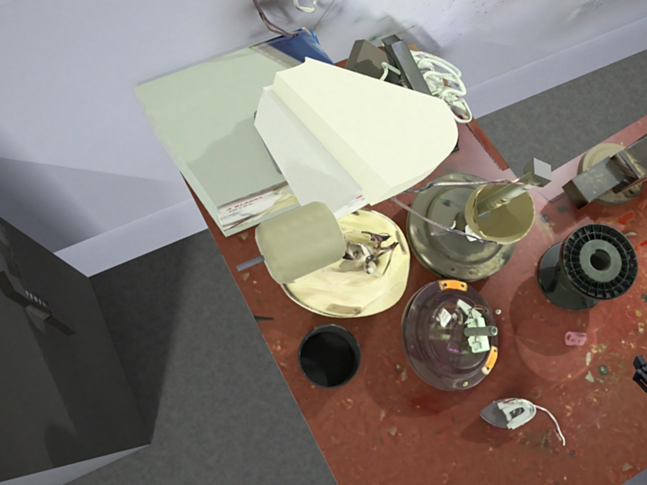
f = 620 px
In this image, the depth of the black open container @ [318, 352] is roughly 115.6 cm.
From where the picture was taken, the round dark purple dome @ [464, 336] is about 110.1 cm away.
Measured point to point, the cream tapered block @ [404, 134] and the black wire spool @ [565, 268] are 42.6 cm apart.
